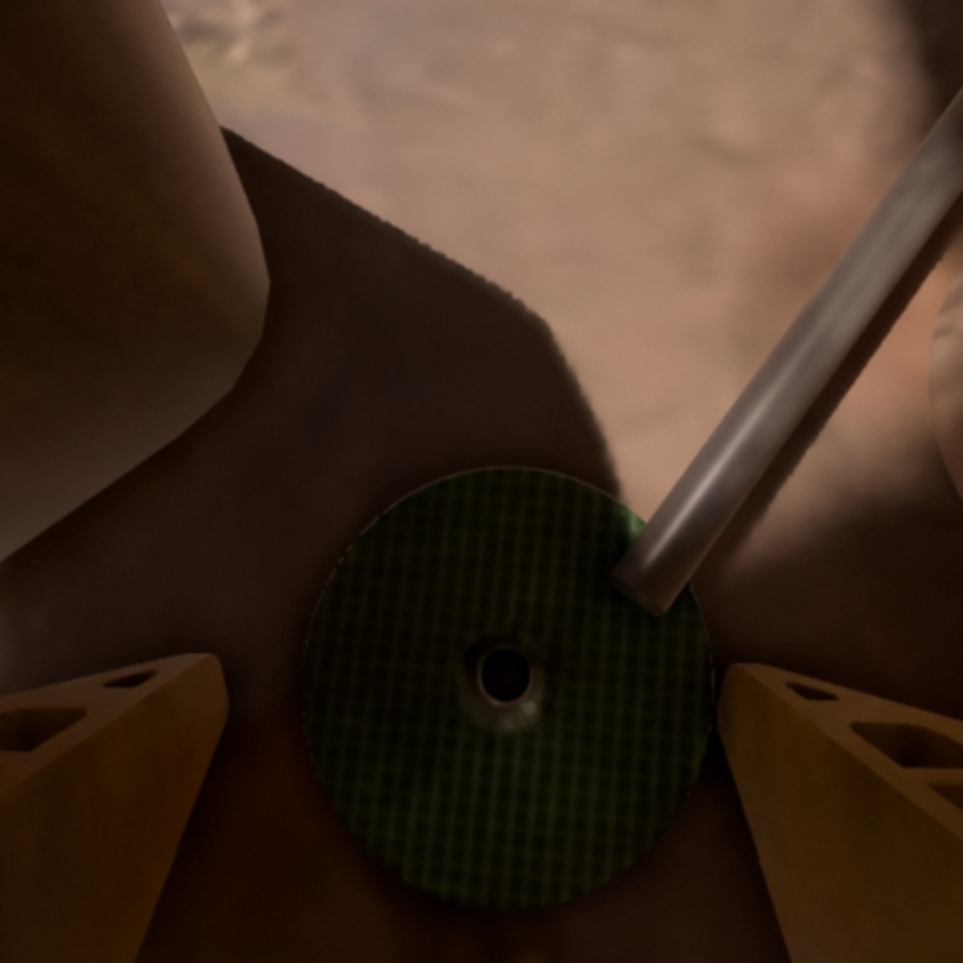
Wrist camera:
The approach depth from the fingertips to the point at (876, 286) is about 29 mm.
The approach depth from the fingertips to the point at (253, 345) is about 27 mm.
The approach depth from the fingertips to the point at (768, 408) is about 18 mm.
The arm's lateral step to align the jaws with the point at (876, 286) is 71 mm to the right.
